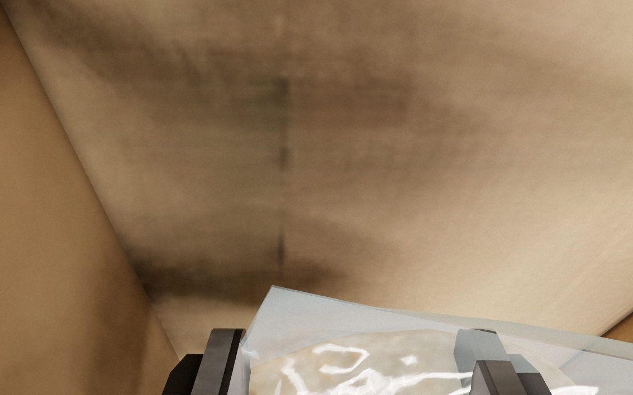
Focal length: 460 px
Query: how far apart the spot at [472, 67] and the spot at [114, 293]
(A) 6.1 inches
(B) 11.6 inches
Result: A
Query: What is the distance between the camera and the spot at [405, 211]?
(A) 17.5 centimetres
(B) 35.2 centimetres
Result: A
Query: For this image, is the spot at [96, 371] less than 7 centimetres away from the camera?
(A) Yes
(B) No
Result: B
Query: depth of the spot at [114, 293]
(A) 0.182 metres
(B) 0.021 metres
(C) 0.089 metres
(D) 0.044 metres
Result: A
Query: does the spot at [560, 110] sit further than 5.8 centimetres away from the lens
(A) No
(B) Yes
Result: B
